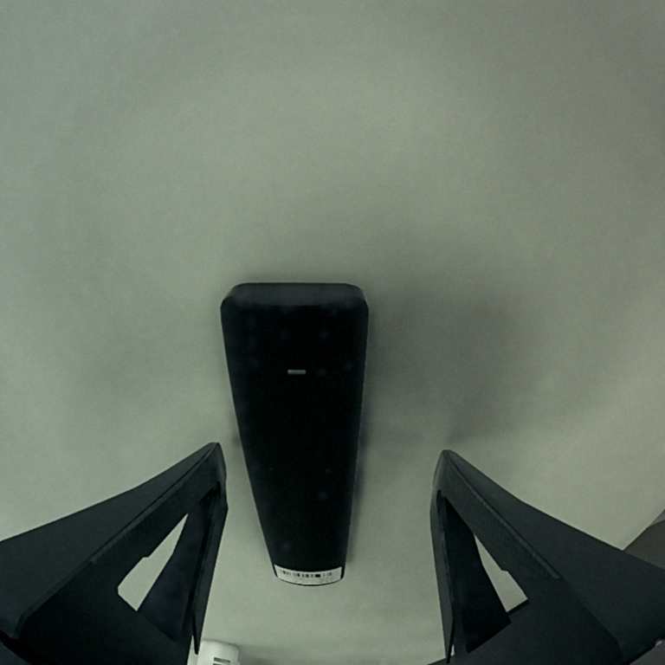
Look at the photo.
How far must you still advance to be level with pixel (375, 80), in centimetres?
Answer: 0.8 cm
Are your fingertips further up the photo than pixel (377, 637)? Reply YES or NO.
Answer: YES
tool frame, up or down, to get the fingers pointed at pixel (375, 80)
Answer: up
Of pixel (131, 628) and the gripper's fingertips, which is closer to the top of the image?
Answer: the gripper's fingertips
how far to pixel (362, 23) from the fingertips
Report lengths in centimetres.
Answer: 11.9 cm
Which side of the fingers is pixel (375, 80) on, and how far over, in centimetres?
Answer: right 1.1 cm
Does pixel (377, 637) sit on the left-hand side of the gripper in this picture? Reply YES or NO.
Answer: NO
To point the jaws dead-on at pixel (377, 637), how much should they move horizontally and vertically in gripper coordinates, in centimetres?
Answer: right 4.7 cm; down 30.3 cm
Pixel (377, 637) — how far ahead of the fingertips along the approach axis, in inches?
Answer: 1.1 in
